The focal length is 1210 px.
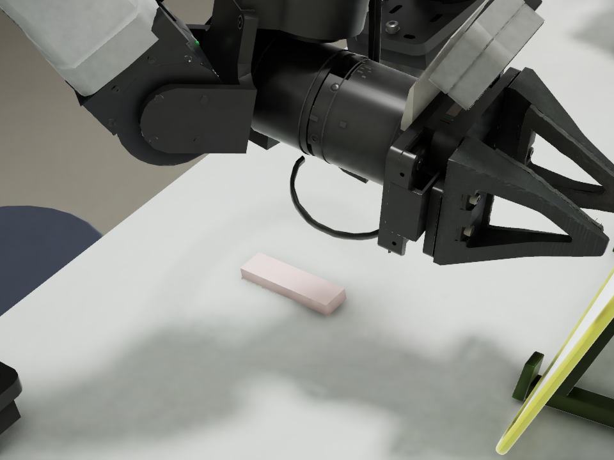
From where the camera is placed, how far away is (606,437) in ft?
2.187

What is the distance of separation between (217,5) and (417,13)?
1.340 feet

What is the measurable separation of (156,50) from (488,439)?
28.8 cm

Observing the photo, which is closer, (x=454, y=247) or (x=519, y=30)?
(x=519, y=30)

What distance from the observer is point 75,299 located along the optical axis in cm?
83.4

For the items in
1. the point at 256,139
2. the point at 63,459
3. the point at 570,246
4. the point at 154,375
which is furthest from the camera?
the point at 154,375

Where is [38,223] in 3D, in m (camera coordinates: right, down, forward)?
(-0.314, -0.007, 1.417)

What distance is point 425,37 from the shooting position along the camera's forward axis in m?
0.963

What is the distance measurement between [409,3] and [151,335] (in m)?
0.389

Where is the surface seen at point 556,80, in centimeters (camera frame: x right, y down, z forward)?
(20.0, -12.0, 96.8)

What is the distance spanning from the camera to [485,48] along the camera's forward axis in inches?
20.38

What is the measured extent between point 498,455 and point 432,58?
40.8 centimetres

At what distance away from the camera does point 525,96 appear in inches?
23.12

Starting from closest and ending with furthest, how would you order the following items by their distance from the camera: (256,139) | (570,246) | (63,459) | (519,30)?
(519,30)
(570,246)
(256,139)
(63,459)

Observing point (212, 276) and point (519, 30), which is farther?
point (212, 276)

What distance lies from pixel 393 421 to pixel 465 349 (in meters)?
0.072

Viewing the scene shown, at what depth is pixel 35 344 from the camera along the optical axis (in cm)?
80.2

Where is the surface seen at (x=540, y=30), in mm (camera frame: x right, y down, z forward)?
(199, -171, 1036)

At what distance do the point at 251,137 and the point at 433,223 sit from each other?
126 mm

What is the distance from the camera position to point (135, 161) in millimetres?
2358

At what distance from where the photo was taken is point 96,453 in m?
0.714

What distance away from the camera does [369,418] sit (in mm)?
704

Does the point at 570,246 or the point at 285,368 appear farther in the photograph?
the point at 285,368
